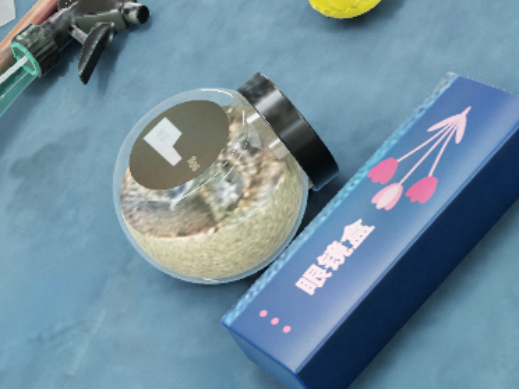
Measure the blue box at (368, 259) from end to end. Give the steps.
Real size ≈ 16.5 cm
Endpoints: (267, 372), (517, 94)
Size in pixels = √((517 − 267)² + (372 − 94)²) = 374 px
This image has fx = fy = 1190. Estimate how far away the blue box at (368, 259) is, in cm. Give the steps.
Distance = focal length × real size ÷ size in pixels = 1190 × 16.5 ÷ 374 = 52.5 cm
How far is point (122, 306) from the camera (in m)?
0.637
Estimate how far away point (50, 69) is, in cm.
78.0
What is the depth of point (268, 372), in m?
0.561
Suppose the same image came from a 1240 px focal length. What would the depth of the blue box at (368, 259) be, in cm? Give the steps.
Distance = focal length × real size ÷ size in pixels = 1240 × 16.5 ÷ 374 = 54.7 cm
